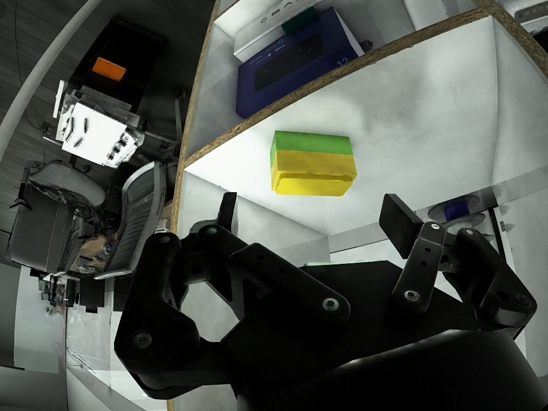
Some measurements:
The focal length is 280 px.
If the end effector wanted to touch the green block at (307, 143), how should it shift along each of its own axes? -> right 0.3 inches, up 0.7 inches, forward 2.5 inches
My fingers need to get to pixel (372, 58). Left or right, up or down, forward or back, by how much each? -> right 1.8 inches, up 3.4 inches, forward 1.2 inches
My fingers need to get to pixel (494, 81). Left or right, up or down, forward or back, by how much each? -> right 6.0 inches, up 3.5 inches, forward 0.9 inches
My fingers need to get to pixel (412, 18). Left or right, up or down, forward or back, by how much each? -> right 9.2 inches, up 7.5 inches, forward 11.9 inches
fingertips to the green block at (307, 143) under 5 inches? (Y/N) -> Y
